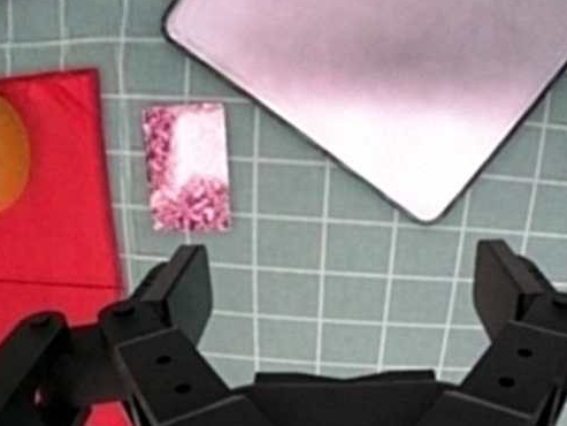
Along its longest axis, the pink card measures 8.6 centimetres.
